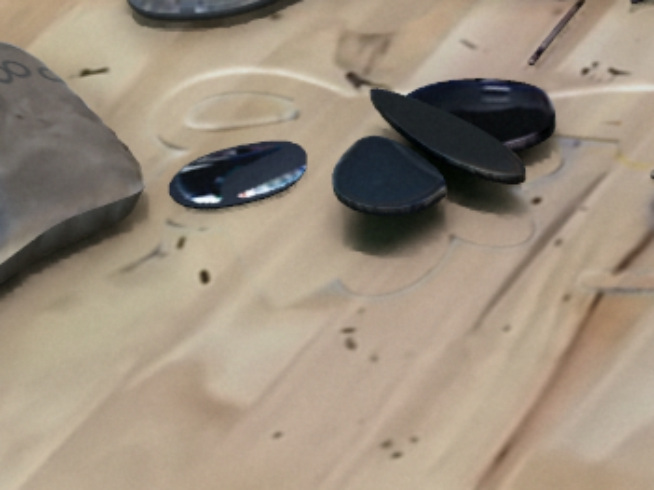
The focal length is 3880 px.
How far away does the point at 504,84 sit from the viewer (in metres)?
1.167

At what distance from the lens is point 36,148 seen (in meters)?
1.159

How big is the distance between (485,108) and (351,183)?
58 millimetres

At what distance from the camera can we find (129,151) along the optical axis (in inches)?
45.85

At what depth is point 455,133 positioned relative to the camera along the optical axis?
3.762 ft

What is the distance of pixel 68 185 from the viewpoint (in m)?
1.144

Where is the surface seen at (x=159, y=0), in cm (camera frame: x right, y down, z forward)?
(-5.3, -7.7, 122.9)

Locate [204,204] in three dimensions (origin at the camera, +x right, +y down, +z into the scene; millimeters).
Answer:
(-37, -12, 1157)

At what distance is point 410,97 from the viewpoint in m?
1.163

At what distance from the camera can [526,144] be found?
1.151 metres

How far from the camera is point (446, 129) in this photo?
1.148m

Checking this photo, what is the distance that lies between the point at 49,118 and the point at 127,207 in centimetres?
4.6
